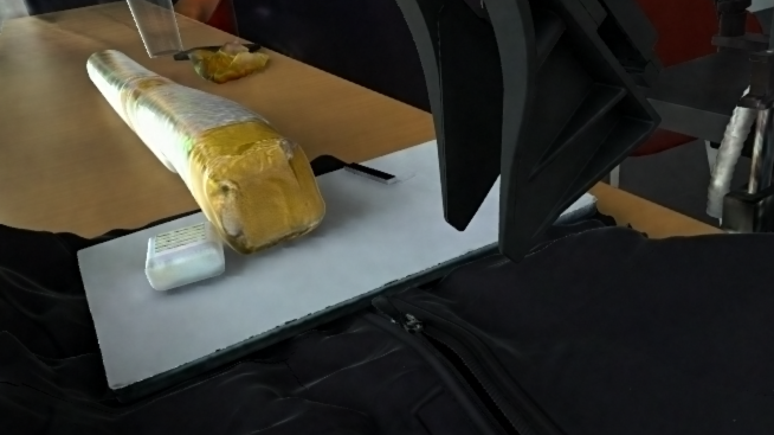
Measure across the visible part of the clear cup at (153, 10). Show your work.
True size ≈ 7.2 cm
Opposite edges: (132, 15), (172, 6)
Size in pixels = √((172 − 132)² + (15 − 6)²) = 41 px
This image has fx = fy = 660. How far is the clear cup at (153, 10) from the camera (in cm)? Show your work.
Distance = focal length × true size / size in pixels = 660 × 7.2 / 41 = 115.9 cm
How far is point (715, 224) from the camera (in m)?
2.012
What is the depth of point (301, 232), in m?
0.423
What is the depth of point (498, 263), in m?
0.373
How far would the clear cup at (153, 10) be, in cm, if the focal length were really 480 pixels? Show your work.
Distance = focal length × true size / size in pixels = 480 × 7.2 / 41 = 84.3 cm
